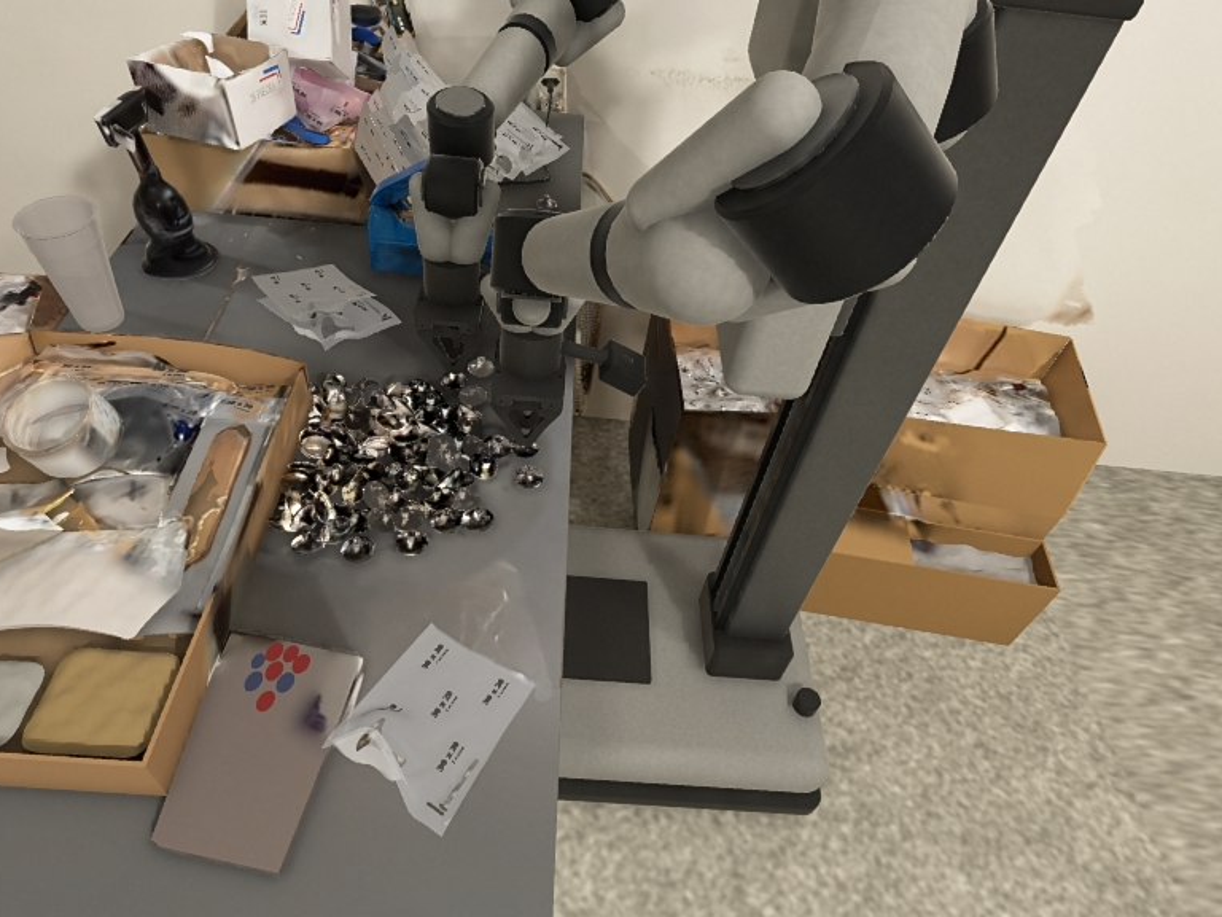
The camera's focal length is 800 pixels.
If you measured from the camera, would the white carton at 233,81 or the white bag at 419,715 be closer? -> white bag
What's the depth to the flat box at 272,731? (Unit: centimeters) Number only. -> 60.9
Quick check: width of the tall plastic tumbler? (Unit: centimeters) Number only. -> 6.6
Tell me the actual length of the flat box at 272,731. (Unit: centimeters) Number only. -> 16.7
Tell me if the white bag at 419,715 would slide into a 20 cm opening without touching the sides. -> Yes.
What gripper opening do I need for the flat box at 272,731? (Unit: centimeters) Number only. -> 10.7
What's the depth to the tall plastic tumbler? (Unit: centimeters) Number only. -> 82.3
